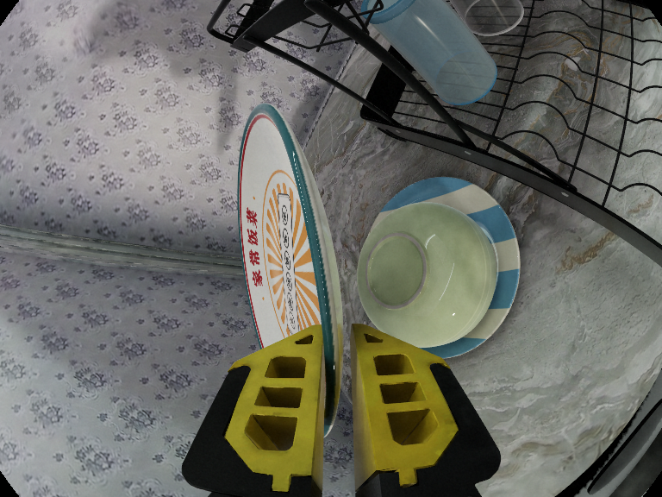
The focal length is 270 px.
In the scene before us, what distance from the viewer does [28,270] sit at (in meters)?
0.28

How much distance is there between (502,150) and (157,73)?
20.81 inches

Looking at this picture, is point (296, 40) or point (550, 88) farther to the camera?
point (296, 40)

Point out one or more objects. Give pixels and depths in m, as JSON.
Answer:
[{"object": "light green bowl", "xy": [421, 262], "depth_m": 0.225}, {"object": "white plate", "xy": [268, 238], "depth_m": 0.211}, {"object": "black dish rack", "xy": [391, 78], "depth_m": 0.304}]

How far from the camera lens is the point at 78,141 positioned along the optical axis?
314 mm

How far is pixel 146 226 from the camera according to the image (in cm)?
47.8

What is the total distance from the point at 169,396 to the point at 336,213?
373mm

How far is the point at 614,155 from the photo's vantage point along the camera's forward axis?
0.473 feet

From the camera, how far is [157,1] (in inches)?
10.12

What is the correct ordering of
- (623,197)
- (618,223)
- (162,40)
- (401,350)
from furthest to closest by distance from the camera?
(162,40) > (623,197) > (618,223) > (401,350)

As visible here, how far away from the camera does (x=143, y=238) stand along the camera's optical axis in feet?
1.60

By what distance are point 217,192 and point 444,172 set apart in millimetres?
436

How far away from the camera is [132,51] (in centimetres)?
28.9

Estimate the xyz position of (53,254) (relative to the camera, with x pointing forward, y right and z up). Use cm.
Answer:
(34.1, -54.2, -1.1)

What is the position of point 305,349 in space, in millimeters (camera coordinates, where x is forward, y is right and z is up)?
(79, -8, -31)

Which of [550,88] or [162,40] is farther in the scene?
[162,40]

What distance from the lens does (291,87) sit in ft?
1.57

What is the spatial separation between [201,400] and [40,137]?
1.751 feet
